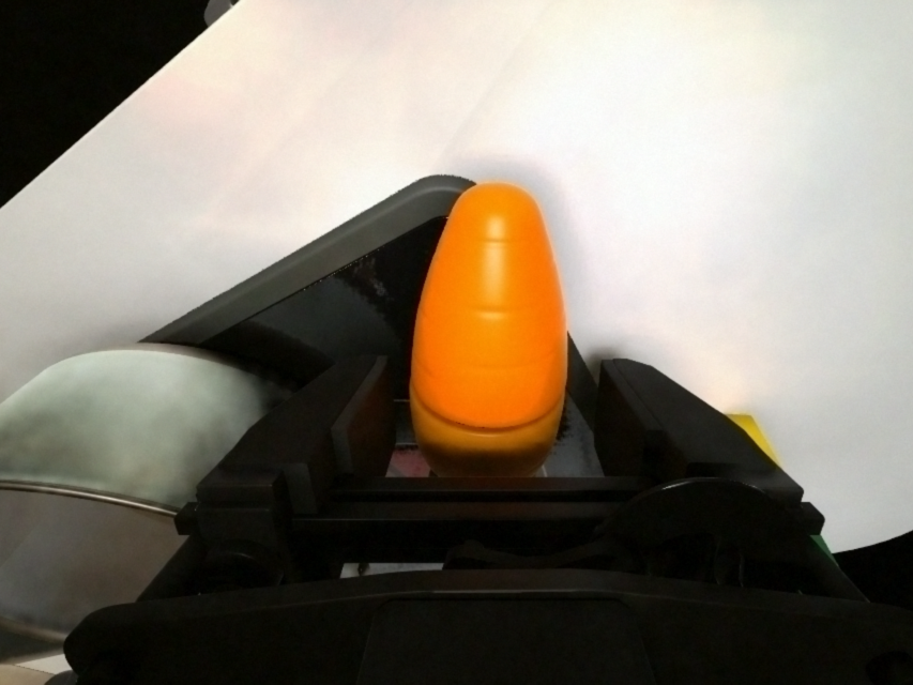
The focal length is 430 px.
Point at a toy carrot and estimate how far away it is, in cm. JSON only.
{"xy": [489, 354], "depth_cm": 8.0}
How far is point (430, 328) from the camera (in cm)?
8.4
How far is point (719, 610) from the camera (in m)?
0.047
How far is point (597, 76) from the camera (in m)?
0.083
